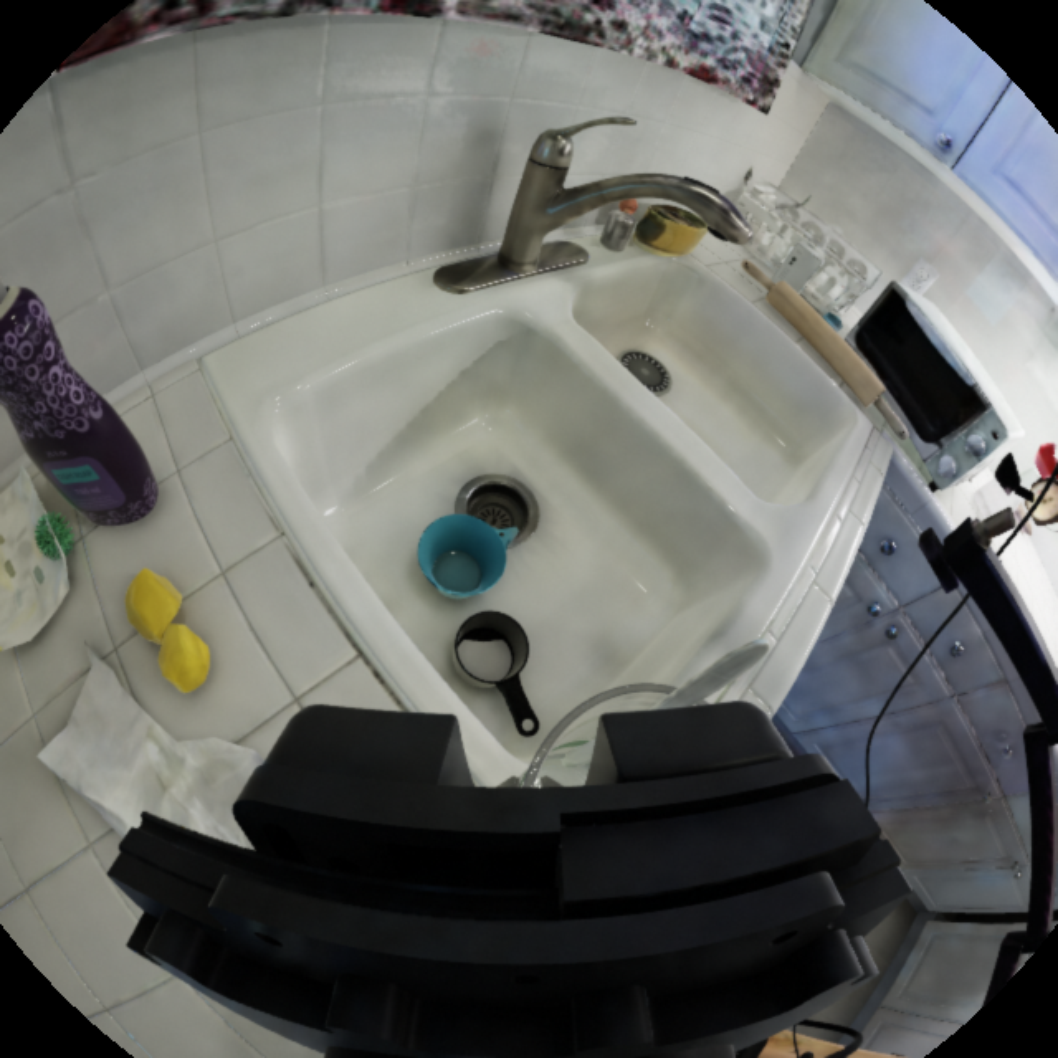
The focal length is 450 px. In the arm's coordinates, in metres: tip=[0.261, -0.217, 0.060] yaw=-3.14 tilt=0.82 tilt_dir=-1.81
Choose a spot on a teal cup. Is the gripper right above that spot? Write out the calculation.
Teal cup: at (453, 561)
Spot straight below the gripper: (473, 766)
Error right in the image ~ -0.006 m
Error up in the image ~ 0.230 m
Image right, in the arm's axes = (cos(yaw), sin(yaw)) = (cos(-3.14), sin(-3.14)) = (-1.000, -0.002)
Image up, in the arm's axes = (-sin(yaw), cos(yaw)) = (0.002, -1.000)
Move = error right * image right + error up * image up = -0.006 * (-1.000, -0.002) + 0.230 * (0.002, -1.000) = (0.006, -0.230) m
Target = tip + move = (0.261, -0.217) + (0.006, -0.230) = (0.267, -0.447) m
Distance to move = sqrt(0.006**2 + (-0.230)**2) = 0.230 m
Lined up (within 0.02 m)? 0.230 >= 0.02, so no
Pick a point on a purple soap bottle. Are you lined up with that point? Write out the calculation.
Purple soap bottle: at (52, 432)
Spot straight below the gripper: (473, 766)
Error right in the image ~ -0.300 m
Error up in the image ~ 0.147 m
Image right, in the arm's axes = (cos(yaw), sin(yaw)) = (cos(-3.14), sin(-3.14)) = (-1.000, -0.002)
Image up, in the arm's axes = (-sin(yaw), cos(yaw)) = (0.002, -1.000)
Move = error right * image right + error up * image up = -0.300 * (-1.000, -0.002) + 0.147 * (0.002, -1.000) = (0.300, -0.146) m
Target = tip + move = (0.261, -0.217) + (0.300, -0.146) = (0.561, -0.363) m
Distance to move = sqrt(0.300**2 + (-0.146)**2) = 0.334 m
Lined up (within 0.02 m)? 0.334 >= 0.02, so no
